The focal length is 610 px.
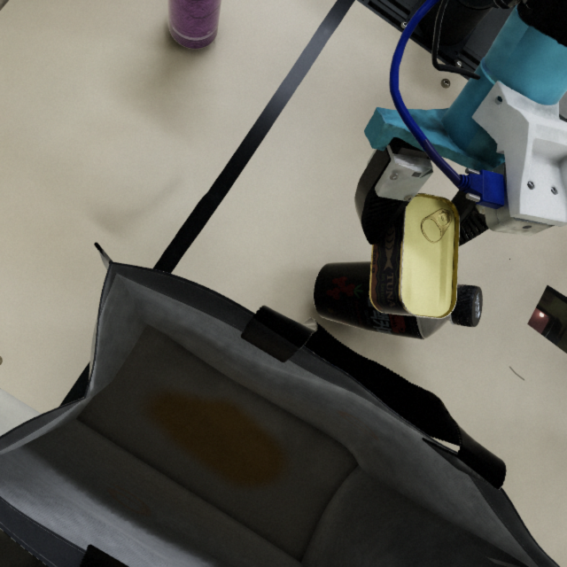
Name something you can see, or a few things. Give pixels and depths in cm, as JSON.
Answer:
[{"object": "gold topped tin", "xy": [431, 260], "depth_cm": 49.7}]

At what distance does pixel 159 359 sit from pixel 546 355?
1.498 ft

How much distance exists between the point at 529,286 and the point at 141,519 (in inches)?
21.10

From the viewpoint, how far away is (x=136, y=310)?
461mm

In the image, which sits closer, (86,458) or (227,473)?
(86,458)

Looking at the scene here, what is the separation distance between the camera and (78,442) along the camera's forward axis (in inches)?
20.45

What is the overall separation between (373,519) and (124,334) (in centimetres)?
25.3

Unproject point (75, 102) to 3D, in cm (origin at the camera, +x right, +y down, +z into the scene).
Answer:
(-22.9, -20.0, 67.4)

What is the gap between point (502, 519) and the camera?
309 millimetres

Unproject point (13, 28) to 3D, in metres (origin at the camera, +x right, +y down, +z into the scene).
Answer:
(-0.297, -0.280, 0.672)

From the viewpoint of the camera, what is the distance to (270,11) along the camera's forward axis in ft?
2.382

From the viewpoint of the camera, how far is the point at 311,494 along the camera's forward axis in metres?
0.653

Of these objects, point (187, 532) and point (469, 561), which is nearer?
point (469, 561)

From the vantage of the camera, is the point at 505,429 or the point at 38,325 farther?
the point at 505,429

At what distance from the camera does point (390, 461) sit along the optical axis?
0.489 m

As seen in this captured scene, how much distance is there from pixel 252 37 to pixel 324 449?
47.9 centimetres

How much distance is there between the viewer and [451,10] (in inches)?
27.37

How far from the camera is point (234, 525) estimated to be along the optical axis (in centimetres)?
59.8
